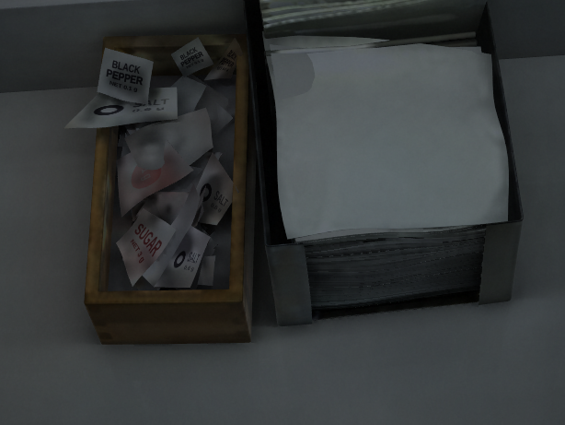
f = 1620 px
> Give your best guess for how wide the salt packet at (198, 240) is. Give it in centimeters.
Just about 1.6 centimetres.
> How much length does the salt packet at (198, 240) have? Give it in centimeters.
Approximately 3.6 centimetres.
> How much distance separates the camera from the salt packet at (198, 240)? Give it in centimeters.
Roughly 91.8 centimetres from the viewpoint.
